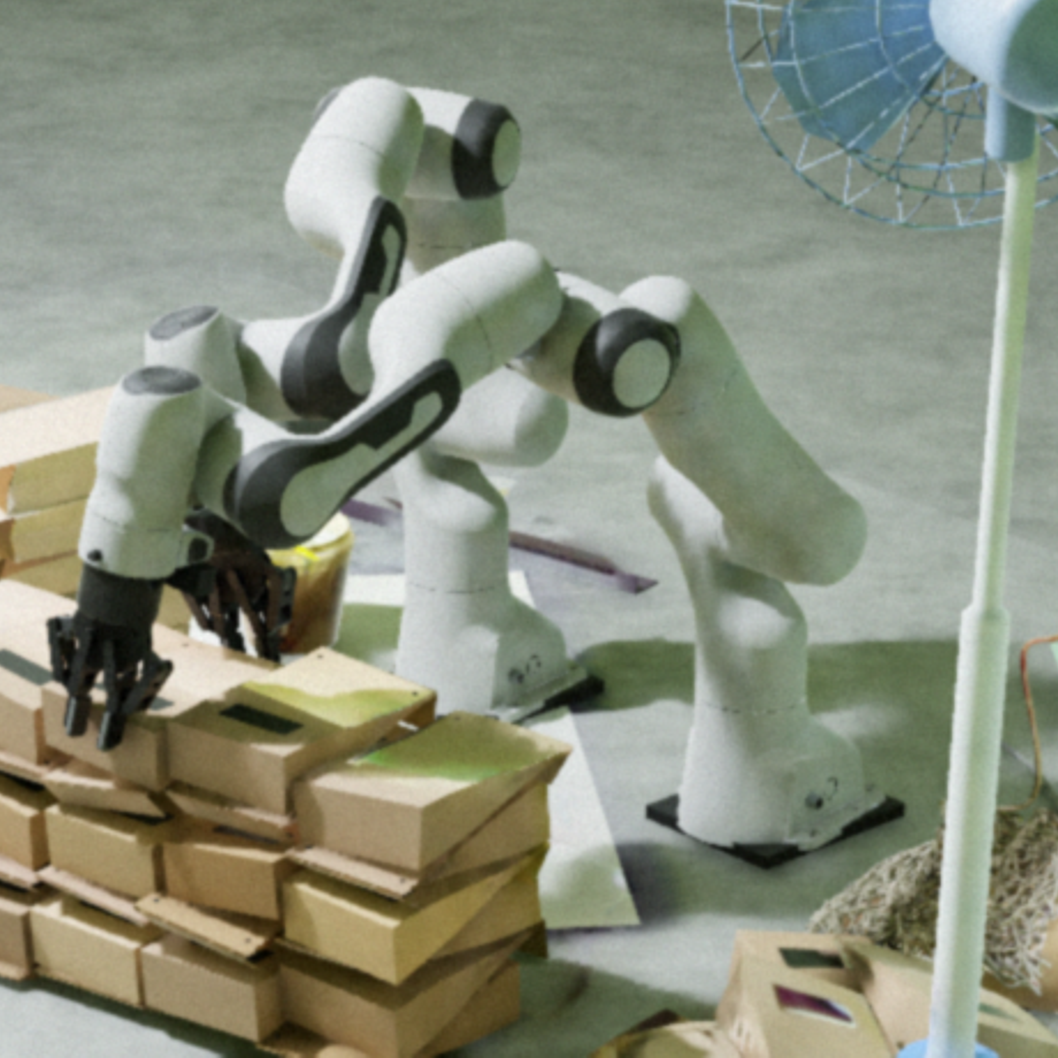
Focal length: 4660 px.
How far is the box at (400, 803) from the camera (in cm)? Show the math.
Real span ≈ 25.9 cm
Edges: (306, 842), (560, 740)
Apparent span = √((560 − 306)² + (842 − 740)²) = 274 px
Distance = focal length × real span ÷ apparent span = 4660 × 25.9 ÷ 274 = 440.5 cm
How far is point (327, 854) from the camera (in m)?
4.131
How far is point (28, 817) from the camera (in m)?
4.320
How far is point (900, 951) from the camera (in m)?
4.420
